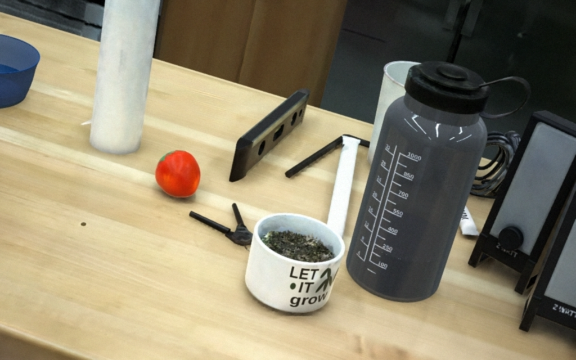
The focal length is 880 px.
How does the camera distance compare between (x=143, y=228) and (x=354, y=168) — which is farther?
(x=354, y=168)

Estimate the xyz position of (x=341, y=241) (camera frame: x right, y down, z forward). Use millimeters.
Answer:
(47, 54, 769)

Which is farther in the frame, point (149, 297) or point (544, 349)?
point (544, 349)

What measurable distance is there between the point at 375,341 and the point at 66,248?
0.279 m

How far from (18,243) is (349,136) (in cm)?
46.9

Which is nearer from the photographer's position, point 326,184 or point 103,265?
point 103,265

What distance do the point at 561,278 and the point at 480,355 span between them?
0.102m

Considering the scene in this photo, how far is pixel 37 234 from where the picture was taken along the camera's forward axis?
0.779 meters

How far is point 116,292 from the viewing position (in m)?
0.730

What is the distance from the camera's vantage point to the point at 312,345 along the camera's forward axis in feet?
2.380

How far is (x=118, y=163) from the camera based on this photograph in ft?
3.026

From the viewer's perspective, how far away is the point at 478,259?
0.887 meters

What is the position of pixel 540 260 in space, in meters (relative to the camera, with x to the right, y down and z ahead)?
(0.246, 0.079, 0.858)

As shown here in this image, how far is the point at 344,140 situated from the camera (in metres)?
1.055

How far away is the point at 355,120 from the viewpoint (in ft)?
3.820

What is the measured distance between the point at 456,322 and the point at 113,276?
0.309 m

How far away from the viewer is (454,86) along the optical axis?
72.2cm
